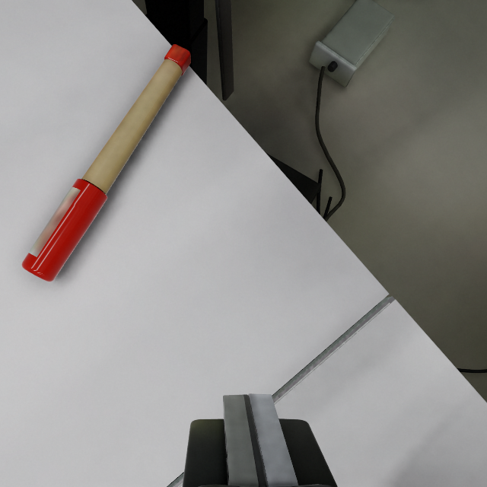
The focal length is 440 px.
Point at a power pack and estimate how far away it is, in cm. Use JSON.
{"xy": [330, 52], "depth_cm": 98.4}
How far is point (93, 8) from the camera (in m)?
0.23
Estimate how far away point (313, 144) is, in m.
1.02
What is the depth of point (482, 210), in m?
0.99
